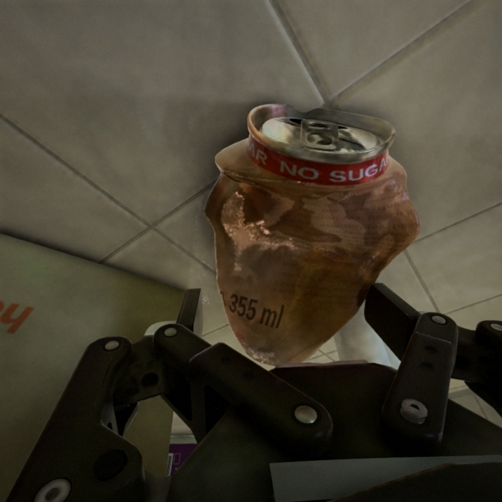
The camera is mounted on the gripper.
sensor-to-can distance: 101 millimetres
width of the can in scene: 91 millimetres
